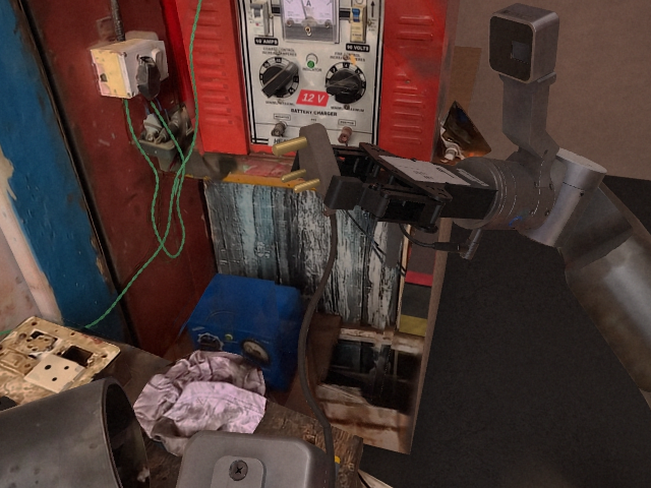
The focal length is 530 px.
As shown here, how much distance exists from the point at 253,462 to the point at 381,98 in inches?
29.22

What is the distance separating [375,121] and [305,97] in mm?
120

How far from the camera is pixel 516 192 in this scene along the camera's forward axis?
0.399 metres

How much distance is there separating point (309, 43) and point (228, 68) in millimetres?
144

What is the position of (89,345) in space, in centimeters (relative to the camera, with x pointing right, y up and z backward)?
(-30.6, -13.1, -69.6)

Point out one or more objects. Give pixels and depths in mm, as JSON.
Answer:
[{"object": "plug", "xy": [318, 171], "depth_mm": 306}]

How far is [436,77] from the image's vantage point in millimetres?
786

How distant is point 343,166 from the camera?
374 millimetres

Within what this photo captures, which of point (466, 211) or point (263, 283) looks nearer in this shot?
point (466, 211)

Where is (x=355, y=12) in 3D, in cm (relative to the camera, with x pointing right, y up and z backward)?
(4.3, 33.4, -76.4)

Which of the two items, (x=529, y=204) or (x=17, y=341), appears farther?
(x=17, y=341)

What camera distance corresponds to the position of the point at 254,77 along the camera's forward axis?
0.857m

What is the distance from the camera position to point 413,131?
2.773 ft

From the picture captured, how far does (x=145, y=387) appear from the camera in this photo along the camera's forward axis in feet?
2.273

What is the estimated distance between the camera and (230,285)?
1.049 metres

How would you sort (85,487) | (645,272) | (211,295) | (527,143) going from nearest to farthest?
(85,487)
(527,143)
(645,272)
(211,295)

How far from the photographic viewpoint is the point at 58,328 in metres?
0.721

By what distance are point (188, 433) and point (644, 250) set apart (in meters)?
0.529
